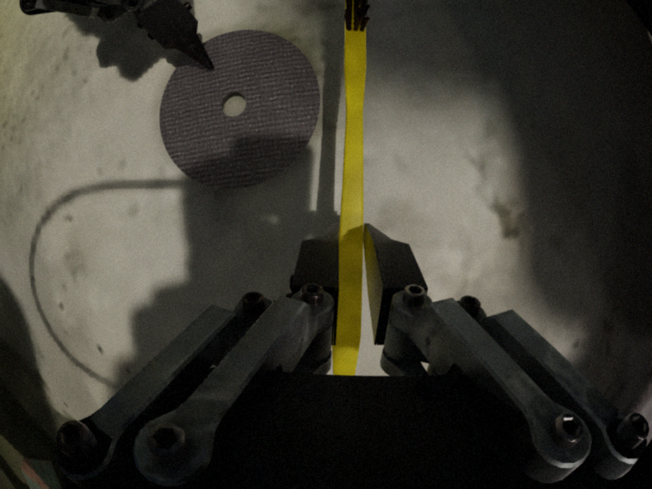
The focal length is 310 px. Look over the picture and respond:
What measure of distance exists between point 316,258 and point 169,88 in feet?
0.54

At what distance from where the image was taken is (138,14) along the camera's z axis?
11.1 cm

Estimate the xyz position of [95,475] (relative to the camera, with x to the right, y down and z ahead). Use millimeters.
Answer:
(-28, 28, 23)

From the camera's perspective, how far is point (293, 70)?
0.17 metres

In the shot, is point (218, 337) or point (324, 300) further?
point (324, 300)

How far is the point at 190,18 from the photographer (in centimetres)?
12.5

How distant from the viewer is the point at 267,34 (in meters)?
0.16

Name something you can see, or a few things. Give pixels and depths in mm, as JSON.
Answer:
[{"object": "grey grinding disc", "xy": [265, 154], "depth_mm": 176}, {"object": "yellow brush", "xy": [353, 271], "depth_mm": 132}]

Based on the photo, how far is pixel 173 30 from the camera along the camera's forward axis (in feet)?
0.41

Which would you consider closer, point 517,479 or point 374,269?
point 517,479

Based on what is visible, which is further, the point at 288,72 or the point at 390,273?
the point at 288,72

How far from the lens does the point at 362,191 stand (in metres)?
0.13

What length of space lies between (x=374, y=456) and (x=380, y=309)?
0.05 metres

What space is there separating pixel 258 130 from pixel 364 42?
3.20 inches

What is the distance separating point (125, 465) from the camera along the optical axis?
28 millimetres

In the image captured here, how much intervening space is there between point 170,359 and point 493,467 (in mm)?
51

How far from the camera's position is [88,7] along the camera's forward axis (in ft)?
0.28

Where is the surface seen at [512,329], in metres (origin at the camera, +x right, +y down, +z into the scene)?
(0.035, 0.016, 0.050)
